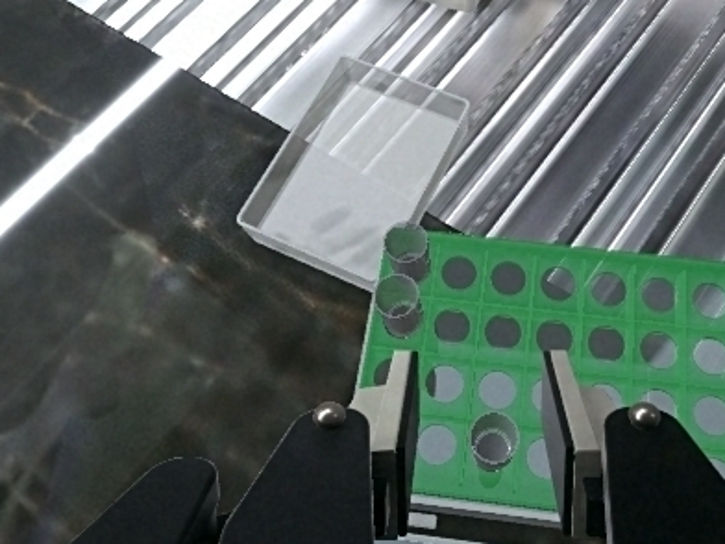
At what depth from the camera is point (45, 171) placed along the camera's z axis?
0.451m

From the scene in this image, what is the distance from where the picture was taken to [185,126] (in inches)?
17.65

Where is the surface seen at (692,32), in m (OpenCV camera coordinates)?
(0.203, -0.147, 0.422)

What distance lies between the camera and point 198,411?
0.388 meters

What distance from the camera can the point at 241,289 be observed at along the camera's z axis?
16.04 inches

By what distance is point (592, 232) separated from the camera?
1.276 ft

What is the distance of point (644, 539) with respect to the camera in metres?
0.087

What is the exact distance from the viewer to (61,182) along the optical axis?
1.465 ft

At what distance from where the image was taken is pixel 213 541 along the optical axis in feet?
0.375

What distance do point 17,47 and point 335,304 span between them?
268 millimetres

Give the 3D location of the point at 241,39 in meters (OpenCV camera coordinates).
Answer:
(-0.072, -0.146, 0.466)

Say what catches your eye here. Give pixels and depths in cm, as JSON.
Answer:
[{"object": "translucent lid", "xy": [343, 150], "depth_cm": 42.6}]
